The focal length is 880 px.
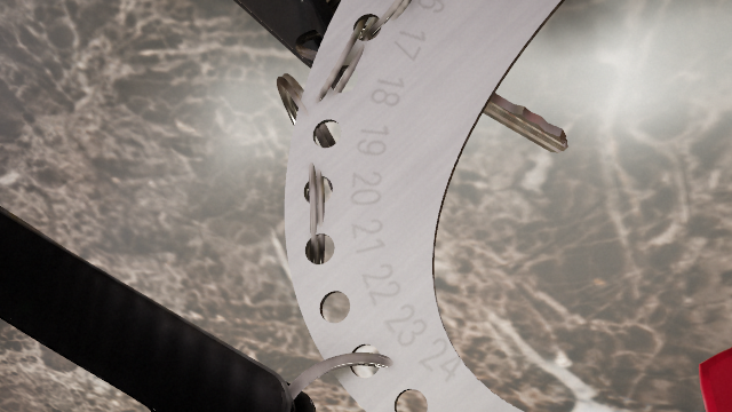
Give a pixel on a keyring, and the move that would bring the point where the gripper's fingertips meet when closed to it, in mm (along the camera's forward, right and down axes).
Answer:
[390, 254], offset (15, 1, -35)

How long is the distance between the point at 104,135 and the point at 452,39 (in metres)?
0.141

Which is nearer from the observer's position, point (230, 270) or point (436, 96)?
point (436, 96)

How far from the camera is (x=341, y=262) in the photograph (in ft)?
0.364

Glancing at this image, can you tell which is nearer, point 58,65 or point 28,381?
point 58,65

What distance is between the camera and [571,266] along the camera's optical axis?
205mm

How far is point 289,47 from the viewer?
162 millimetres

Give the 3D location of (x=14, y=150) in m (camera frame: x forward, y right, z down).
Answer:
(0.247, -0.099, -0.016)

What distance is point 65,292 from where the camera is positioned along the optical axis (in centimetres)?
9.8

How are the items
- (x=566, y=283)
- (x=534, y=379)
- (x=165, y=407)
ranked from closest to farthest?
(x=165, y=407) < (x=566, y=283) < (x=534, y=379)

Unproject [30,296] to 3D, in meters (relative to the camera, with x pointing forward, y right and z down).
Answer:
(0.097, -0.037, 0.010)

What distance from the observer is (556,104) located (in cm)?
17.9

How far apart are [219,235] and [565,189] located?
0.098 m

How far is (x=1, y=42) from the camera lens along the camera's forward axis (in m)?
0.222

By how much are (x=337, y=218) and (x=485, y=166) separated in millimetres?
88

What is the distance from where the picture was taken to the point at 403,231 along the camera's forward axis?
0.358 ft

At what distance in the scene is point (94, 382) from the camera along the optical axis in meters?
0.316
